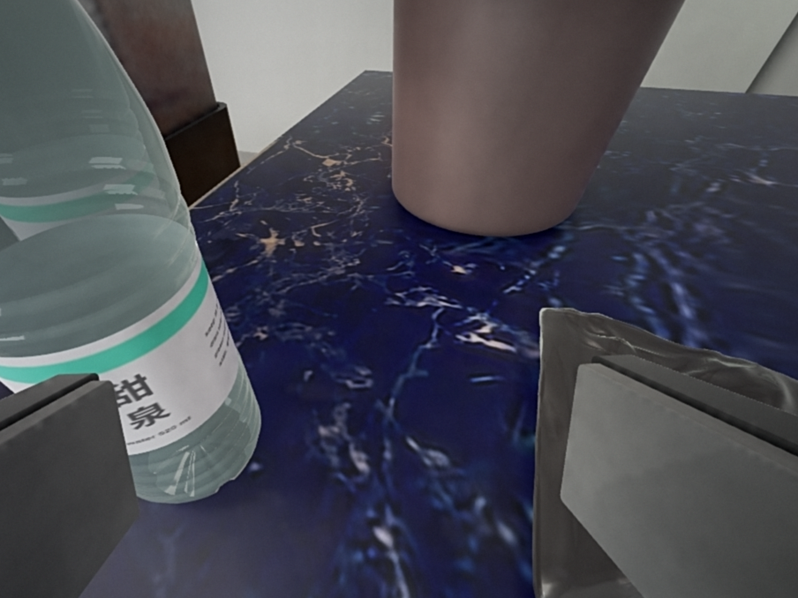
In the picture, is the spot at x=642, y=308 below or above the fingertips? above
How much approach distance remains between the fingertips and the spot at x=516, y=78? 0.184 metres
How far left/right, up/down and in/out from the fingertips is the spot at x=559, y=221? 0.172 metres to the right, then 0.050 metres up, then 0.250 metres forward
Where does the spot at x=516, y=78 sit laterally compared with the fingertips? 0.099 metres to the right
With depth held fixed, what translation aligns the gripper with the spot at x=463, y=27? 0.067 metres to the right, then 0.149 metres up
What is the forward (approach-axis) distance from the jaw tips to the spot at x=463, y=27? 0.187 metres
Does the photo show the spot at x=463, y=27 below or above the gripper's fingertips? above
